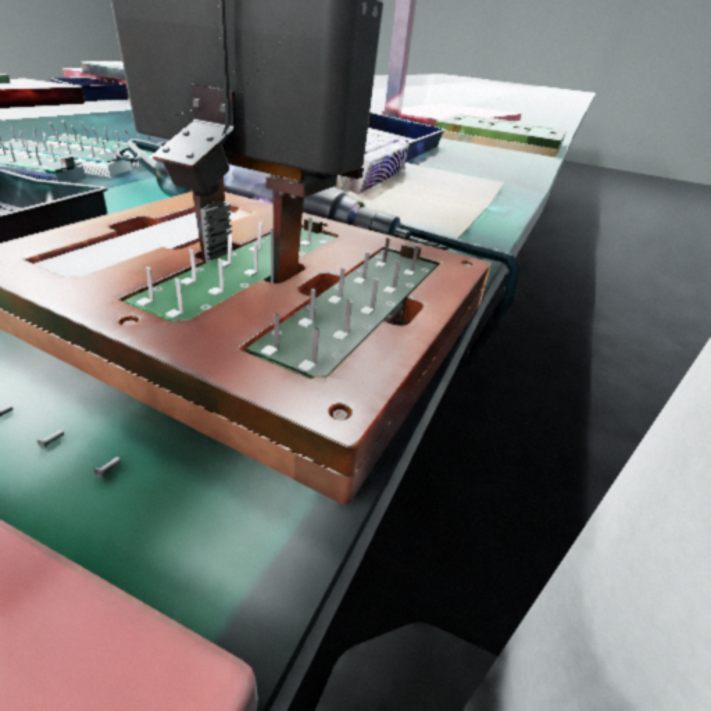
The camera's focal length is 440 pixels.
Q: quick q: the orange fixture tray located at (211, 347) under 53 cm from the cam?
A: Yes
Q: quick q: the green circuit board located at (364, 299) under 20 cm from the cam?
A: No
Q: quick q: the loose heatsinks located at (378, 165) under 98 cm from the cam?
A: Yes
Q: quick q: the surface at (103, 632) under 7 cm from the cam?
A: No
Q: quick q: the surface at (204, 678) under 5 cm from the cam?
A: No
Q: quick q: the surface at (499, 240) under 100 cm from the cam?
A: Yes
Q: between the surface at (229, 699) and the surface at (7, 299) which is further from camera
A: The surface at (7, 299)
Q: quick q: the surface at (136, 164) farther from cam than the surface at (54, 536)?
A: Yes
